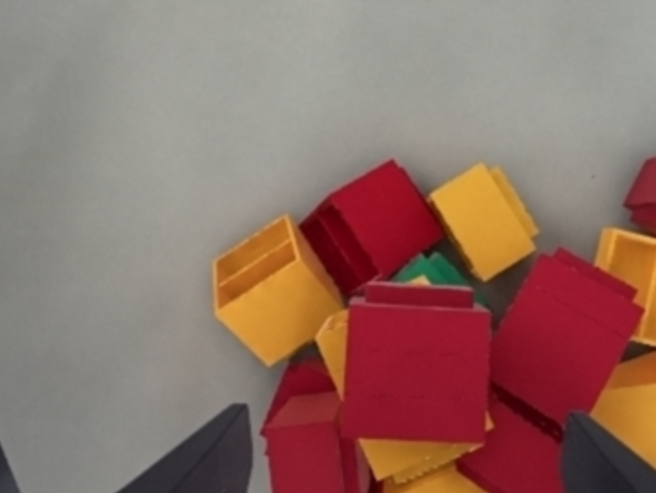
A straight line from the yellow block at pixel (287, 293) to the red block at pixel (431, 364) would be 7.1 centimeters long.
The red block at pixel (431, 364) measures 3.1 centimeters across.
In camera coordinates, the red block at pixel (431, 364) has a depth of 12.5 centimeters.
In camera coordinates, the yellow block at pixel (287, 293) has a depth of 18.1 centimeters.
